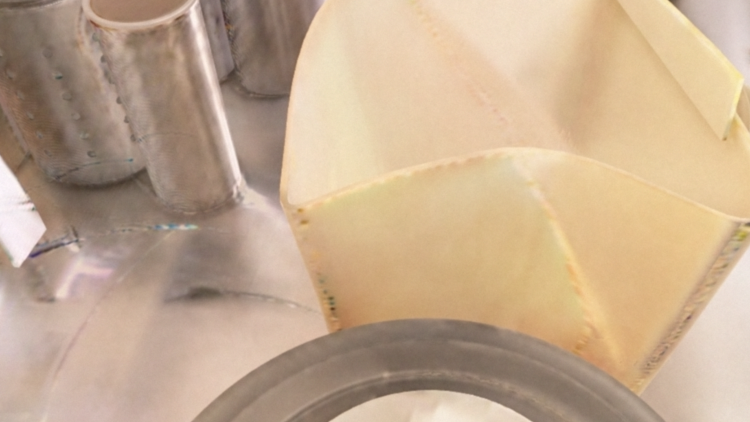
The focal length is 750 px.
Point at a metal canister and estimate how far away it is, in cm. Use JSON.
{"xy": [134, 10], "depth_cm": 40.6}
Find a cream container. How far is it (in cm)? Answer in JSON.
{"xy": [418, 180], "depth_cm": 25.3}
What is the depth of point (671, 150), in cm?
32.1
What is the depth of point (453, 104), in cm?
38.6
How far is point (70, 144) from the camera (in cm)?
49.4
